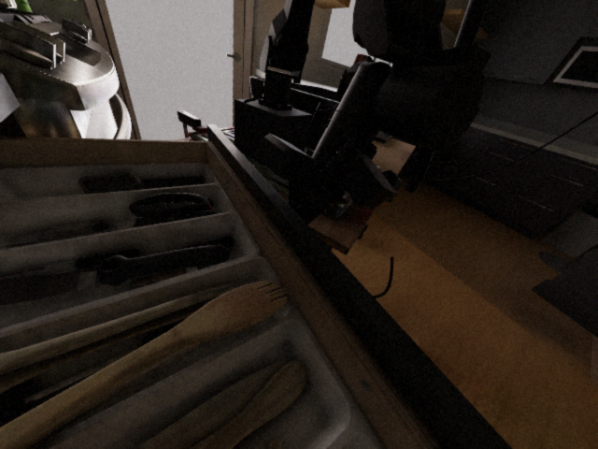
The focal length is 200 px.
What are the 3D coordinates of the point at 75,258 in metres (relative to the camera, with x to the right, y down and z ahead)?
(-0.257, 0.039, 0.229)

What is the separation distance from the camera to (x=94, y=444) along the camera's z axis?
0.438ft

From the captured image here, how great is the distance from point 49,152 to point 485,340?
1.85 m

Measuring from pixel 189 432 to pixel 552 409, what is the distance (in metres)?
1.66

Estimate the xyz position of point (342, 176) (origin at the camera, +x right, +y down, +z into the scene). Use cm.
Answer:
(4.7, -5.3, 21.7)

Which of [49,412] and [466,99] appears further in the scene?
[466,99]

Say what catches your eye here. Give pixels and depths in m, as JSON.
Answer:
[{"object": "drawer", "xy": [365, 330], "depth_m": 0.153}, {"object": "wooden spatula", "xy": [216, 316], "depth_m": 0.170}, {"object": "wooden utensil", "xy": [28, 372], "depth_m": 0.139}, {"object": "black-handled kitchen utensil", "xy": [129, 267], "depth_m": 0.215}, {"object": "pale wooden spoon", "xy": [64, 343], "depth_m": 0.148}]

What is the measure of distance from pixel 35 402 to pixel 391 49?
396 millimetres

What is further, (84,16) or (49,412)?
(84,16)

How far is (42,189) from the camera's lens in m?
0.32

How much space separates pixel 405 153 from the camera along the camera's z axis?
41.20 inches

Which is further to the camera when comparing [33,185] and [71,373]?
[33,185]

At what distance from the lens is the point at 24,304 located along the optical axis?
201 millimetres

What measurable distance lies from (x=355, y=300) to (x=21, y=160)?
19.47 inches

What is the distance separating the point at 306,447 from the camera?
16.0cm

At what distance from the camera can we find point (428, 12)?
17.4cm

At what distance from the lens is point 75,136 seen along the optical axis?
0.33m

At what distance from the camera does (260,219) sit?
0.25 meters
